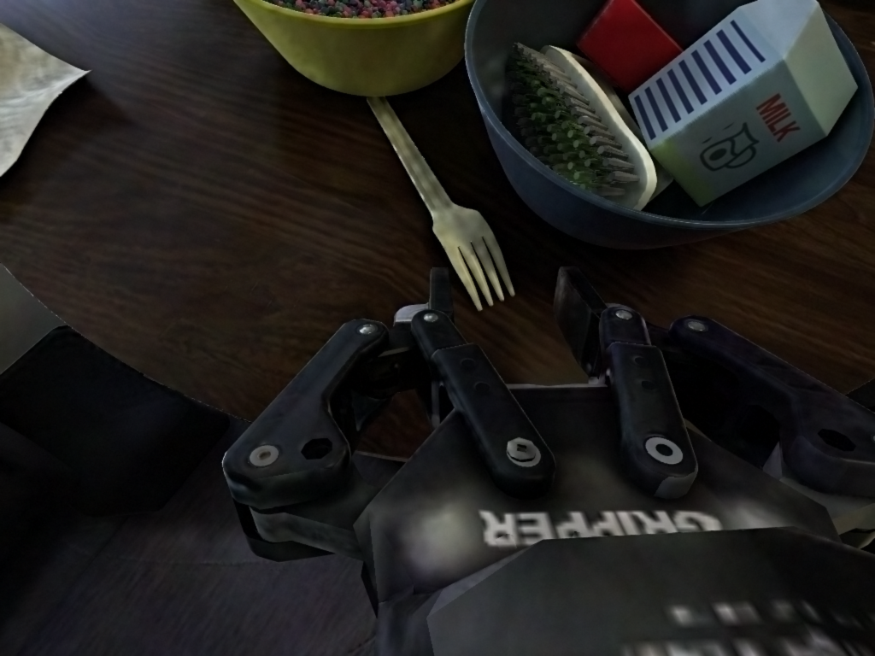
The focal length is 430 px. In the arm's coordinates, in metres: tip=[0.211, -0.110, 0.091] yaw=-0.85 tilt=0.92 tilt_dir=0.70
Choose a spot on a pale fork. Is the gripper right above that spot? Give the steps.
Pale fork: pixel (453, 219)
Going straight down, the gripper lands at: (487, 321)
Offset right in the image ≈ -0.017 m
Offset up in the image ≈ 0.049 m
Image right, in the arm's axes = (cos(yaw), sin(yaw)) = (cos(-0.85), sin(-0.85)) = (0.660, -0.751)
Image up, in the arm's axes = (-sin(yaw), cos(yaw)) = (0.751, 0.660)
Move = offset right · image right + offset up · image up = -0.017 · (0.660, -0.751) + 0.049 · (0.751, 0.660) = (0.026, 0.045) m
Goal = tip + move = (0.211, -0.110) + (0.026, 0.045) = (0.237, -0.065) m
Length of the move = √(0.026² + 0.045²) = 0.052 m
Lined up (within 0.02 m)? 0.052 ≥ 0.02, so no
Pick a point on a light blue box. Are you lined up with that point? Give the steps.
Light blue box: pixel (775, 106)
Going straight down, the gripper lands at: (487, 321)
Offset right in the image ≈ 0.113 m
Offset up in the image ≈ 0.068 m
Image right, in the arm's axes = (cos(yaw), sin(yaw)) = (cos(-0.85), sin(-0.85)) = (0.660, -0.751)
Image up, in the arm's axes = (-sin(yaw), cos(yaw)) = (0.751, 0.660)
Move = offset right · image right + offset up · image up = 0.113 · (0.660, -0.751) + 0.068 · (0.751, 0.660) = (0.126, -0.040) m
Goal = tip + move = (0.211, -0.110) + (0.126, -0.040) = (0.337, -0.150) m
Length of the move = √(0.126² + (-0.040)²) = 0.132 m
Lined up (within 0.02 m)? 0.132 ≥ 0.02, so no
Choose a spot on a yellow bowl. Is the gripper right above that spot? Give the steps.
Yellow bowl: pixel (397, 61)
Going straight down, the gripper lands at: (487, 321)
Offset right in the image ≈ -0.044 m
Offset up in the image ≈ 0.128 m
Image right, in the arm's axes = (cos(yaw), sin(yaw)) = (cos(-0.85), sin(-0.85)) = (0.660, -0.751)
Image up, in the arm's axes = (-sin(yaw), cos(yaw)) = (0.751, 0.660)
Move = offset right · image right + offset up · image up = -0.044 · (0.660, -0.751) + 0.128 · (0.751, 0.660) = (0.067, 0.118) m
Goal = tip + move = (0.211, -0.110) + (0.067, 0.118) = (0.278, 0.008) m
Length of the move = √(0.067² + 0.118²) = 0.136 m
Lined up (within 0.02 m)? 0.136 ≥ 0.02, so no
